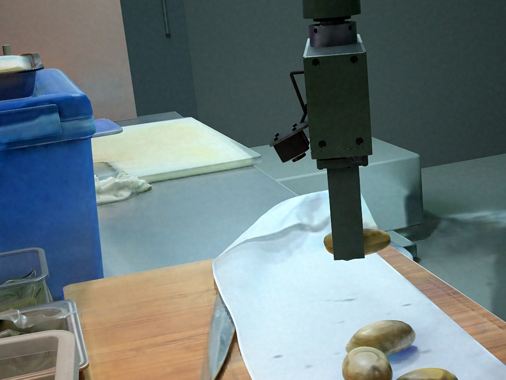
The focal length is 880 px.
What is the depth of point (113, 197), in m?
1.544
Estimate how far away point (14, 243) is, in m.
1.037
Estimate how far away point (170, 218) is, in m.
1.404
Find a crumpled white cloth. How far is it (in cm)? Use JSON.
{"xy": [115, 192], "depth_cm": 155.2}
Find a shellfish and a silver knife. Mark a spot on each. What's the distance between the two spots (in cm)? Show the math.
Shellfish: pixel (365, 372), depth ≈ 67.7 cm
Silver knife: pixel (223, 316), depth ≈ 85.7 cm
Difference across the image ≈ 12.7 cm
Depth difference = 85.7 - 67.7 = 18.0 cm
Total distance = sqrt(difference across the image^2 + depth difference^2) = sqrt(12.7^2 + 18.0^2) = 22.0 cm
